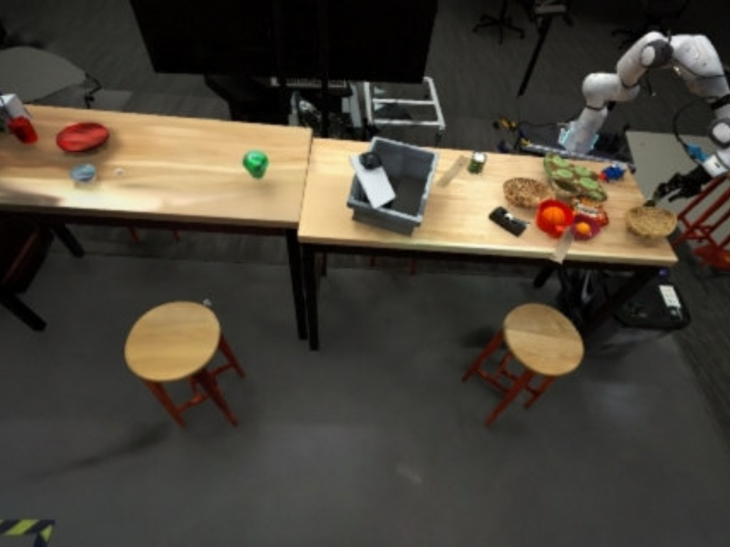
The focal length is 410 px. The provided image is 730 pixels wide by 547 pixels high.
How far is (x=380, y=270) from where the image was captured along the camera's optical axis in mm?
2726

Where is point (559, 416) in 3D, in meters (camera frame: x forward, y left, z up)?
(2.217, -1.072, -0.786)

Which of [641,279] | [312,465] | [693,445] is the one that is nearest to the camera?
[641,279]

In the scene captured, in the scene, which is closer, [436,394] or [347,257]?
[436,394]

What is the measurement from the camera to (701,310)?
2.698 meters

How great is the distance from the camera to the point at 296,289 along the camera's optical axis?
1964 millimetres

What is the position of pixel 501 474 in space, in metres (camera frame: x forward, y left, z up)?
(2.027, -0.685, -1.006)

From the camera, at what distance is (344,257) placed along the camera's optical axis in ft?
9.095

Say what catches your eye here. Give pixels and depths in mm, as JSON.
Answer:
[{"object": "stool", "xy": [537, 337], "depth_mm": 1725}, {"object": "flat white slab", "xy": [383, 192], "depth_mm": 1571}, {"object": "wicker basket", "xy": [647, 228], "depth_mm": 1687}, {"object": "red bowl", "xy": [547, 224], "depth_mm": 1579}, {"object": "gray storage bin", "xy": [423, 164], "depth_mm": 1661}]

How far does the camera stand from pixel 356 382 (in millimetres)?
2265

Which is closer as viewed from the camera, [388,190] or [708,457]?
[388,190]

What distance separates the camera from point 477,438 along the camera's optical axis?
2123 mm

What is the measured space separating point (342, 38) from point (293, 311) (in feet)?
5.204

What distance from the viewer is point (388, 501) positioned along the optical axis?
75.99 inches

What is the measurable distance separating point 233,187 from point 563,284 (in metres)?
1.882

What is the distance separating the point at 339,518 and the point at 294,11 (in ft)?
8.336

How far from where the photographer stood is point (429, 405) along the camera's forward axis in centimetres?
221.0

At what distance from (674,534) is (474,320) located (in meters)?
1.396
